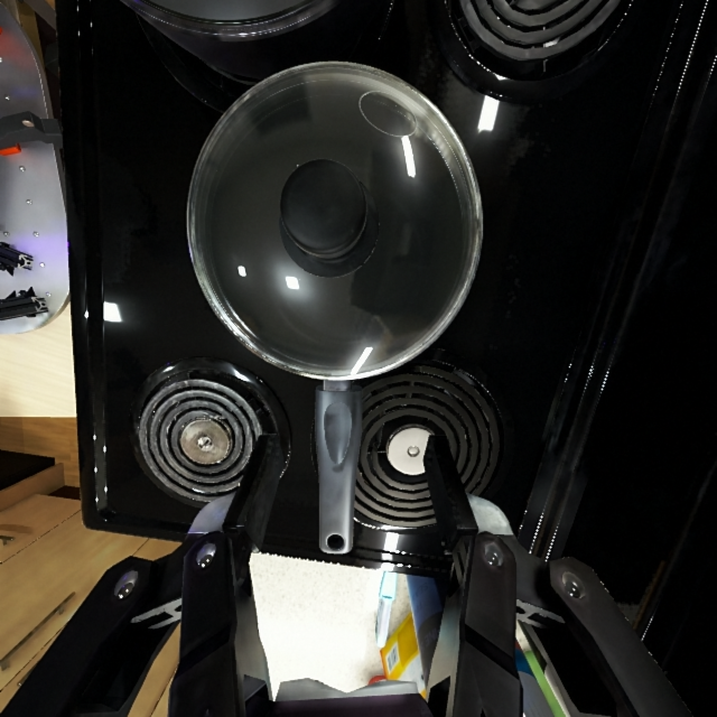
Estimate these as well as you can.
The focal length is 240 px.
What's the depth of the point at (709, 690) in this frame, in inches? About 5.9 inches
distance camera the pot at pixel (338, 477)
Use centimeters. About 18.3 centimeters
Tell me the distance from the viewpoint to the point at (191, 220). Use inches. About 6.0 inches
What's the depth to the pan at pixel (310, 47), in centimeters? About 16.7 centimeters
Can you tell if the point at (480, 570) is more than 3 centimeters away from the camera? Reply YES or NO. YES
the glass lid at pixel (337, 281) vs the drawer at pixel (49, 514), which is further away The drawer
